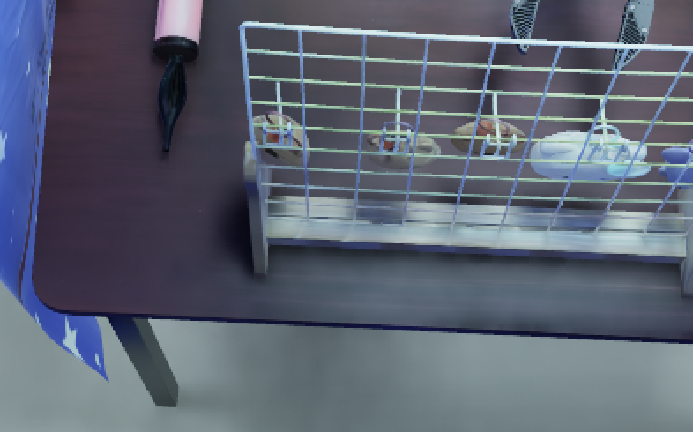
Tell me the distance from the camera to the spot at pixel <205, 272>. Reply in plain English.
As far as I can tell, the spot at pixel <205, 272> is 1.57 m from the camera.

Tell me the distance from the camera to the spot at pixel <341, 401>. Reply in plain English.
As far as I can tell, the spot at pixel <341, 401> is 2.28 m from the camera.

Tell me the distance from the camera to the white wire grid display rack at <499, 238>. Reply in plain English.
As far as I can tell, the white wire grid display rack at <499, 238> is 1.56 m from the camera.

Tell me the distance from the camera to the spot at pixel <277, 402>. Reply in plain English.
As far as I can tell, the spot at pixel <277, 402> is 2.28 m from the camera.

Tell me the distance from the camera to the spot at pixel <469, 170>. Reply in plain English.
As far as I can tell, the spot at pixel <469, 170> is 1.61 m from the camera.

Tell me the distance from the camera to the spot at pixel <371, 335>. Reply in plain English.
As far as I can tell, the spot at pixel <371, 335> is 2.31 m from the camera.

From this vantage point, how far off is the spot at pixel <127, 198>? Reply in plain English.
The distance from the camera to the spot at pixel <127, 198> is 1.60 m.

I'd like the distance from the camera to the spot at pixel <602, 205>. Reply in plain English.
Looking through the camera, the spot at pixel <602, 205> is about 1.60 m away.

